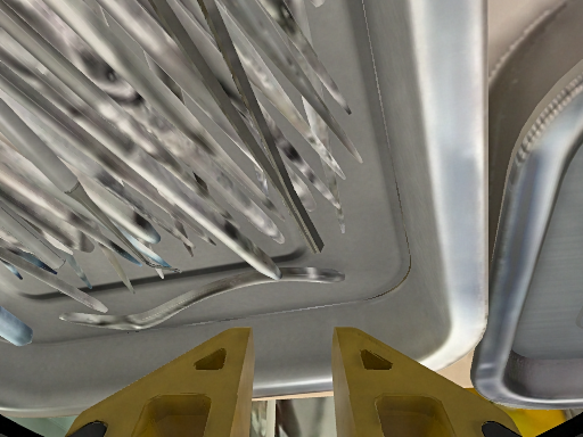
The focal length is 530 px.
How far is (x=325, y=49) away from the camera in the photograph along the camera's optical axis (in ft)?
0.40

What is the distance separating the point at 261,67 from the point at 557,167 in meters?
0.07

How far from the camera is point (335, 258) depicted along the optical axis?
18.2 cm

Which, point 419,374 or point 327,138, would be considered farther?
point 327,138

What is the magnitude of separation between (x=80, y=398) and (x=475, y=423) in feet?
0.59

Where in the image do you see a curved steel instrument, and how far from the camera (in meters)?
[304, 272], 0.181 meters

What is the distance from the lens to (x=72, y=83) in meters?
0.12

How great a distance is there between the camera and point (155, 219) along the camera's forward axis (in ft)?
0.51

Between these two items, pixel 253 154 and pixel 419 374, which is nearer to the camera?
pixel 419 374

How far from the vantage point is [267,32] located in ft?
0.35

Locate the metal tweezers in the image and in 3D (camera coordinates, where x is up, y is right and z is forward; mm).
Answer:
(224,40), at (35, -13, 103)

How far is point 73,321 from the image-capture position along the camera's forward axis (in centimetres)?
20.9

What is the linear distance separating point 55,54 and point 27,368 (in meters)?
0.16

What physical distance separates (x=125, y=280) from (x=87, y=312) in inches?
1.40

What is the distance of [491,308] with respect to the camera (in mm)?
168

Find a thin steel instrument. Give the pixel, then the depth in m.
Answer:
[253, 64], 0.113 m

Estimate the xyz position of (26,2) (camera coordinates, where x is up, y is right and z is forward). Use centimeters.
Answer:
(4.1, -5.1, 10.2)

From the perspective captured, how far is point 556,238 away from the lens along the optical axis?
0.17 metres

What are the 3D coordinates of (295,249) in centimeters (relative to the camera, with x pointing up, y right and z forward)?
(-1.0, 0.1, 17.8)

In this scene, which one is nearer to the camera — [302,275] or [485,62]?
[485,62]
